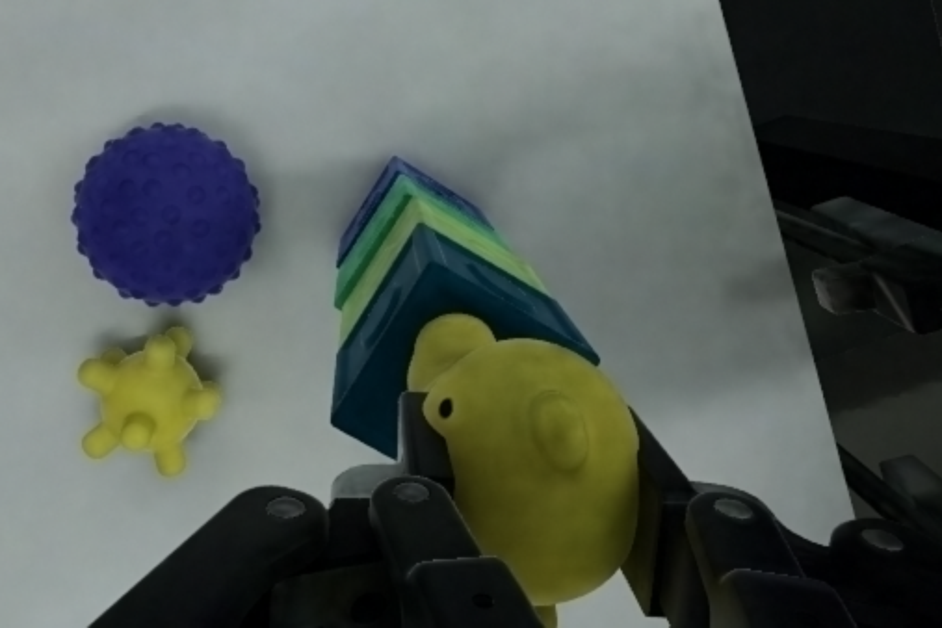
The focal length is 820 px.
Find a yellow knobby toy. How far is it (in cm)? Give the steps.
Position in the image: (157, 400)
Edge pixels: (100, 407), (220, 398)
Apparent size = √((220 - 100)² + (407 - 398)²) = 120 px
True size ≈ 6.0 cm
Depth = focal length × true size / apparent size = 820 × 6.0 / 120 = 41.0 cm
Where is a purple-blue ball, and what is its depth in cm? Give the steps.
Position in the image: (190, 236)
Edge pixels: (72, 214), (257, 214)
Apparent size = 257 - 72 = 185 px
True size ≈ 8.1 cm
Depth = focal length × true size / apparent size = 820 × 8.1 / 185 = 35.9 cm
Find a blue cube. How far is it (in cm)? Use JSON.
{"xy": [374, 197], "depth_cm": 39.1}
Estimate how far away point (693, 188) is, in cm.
42.5
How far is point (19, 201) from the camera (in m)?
0.429
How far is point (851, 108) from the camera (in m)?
0.953
